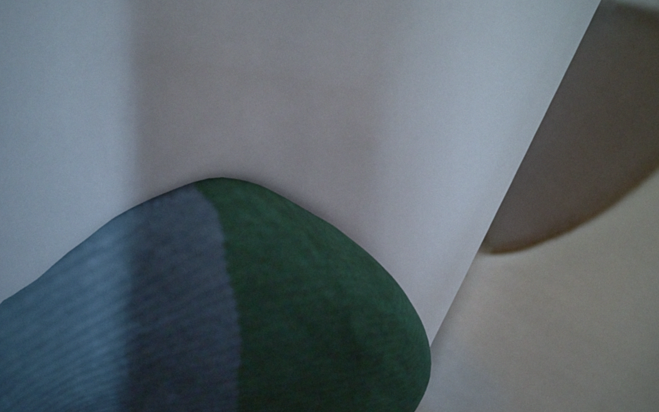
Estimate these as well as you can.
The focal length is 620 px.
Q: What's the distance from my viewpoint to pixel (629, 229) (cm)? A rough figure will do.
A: 19 centimetres
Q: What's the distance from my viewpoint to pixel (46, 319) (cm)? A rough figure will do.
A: 7 centimetres
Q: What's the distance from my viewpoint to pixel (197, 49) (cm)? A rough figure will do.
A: 7 centimetres
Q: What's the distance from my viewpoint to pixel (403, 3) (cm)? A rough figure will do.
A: 9 centimetres
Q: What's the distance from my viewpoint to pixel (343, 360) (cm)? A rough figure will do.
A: 9 centimetres
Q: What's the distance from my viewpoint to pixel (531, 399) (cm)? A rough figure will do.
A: 23 centimetres
